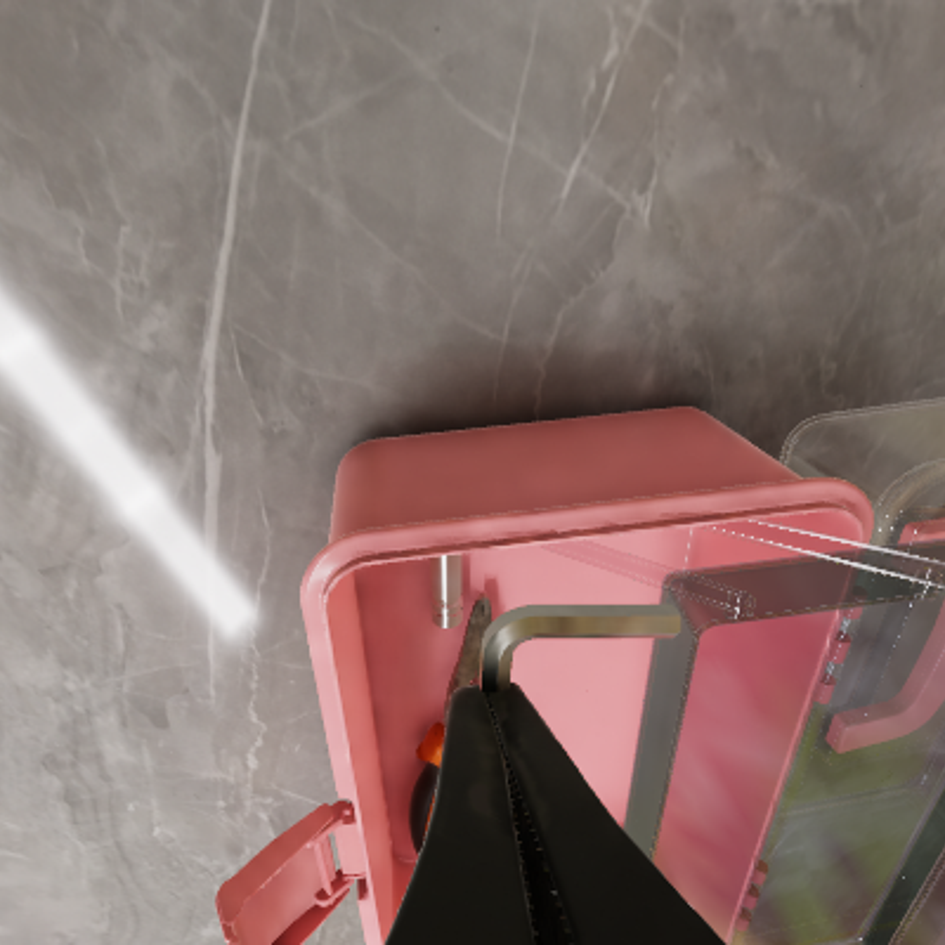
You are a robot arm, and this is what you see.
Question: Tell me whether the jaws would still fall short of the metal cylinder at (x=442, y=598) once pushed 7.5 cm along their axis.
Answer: yes

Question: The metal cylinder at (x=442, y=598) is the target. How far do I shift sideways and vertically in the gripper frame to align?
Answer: 0.1 cm right, 8.4 cm down

